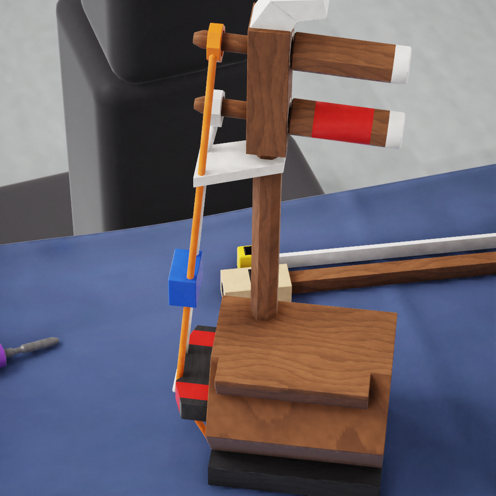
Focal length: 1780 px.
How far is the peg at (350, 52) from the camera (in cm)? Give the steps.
Physical size ≈ 1.6 cm
Opposite edges: (347, 77), (352, 39)
Size in pixels = √((352 - 347)² + (77 - 39)²) = 38 px
Distance from the camera = focal length × physical size / size in pixels = 1780 × 1.6 / 38 = 74.9 cm
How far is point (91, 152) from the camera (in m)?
1.406
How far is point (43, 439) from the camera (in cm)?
93.6
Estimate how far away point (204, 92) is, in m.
1.355
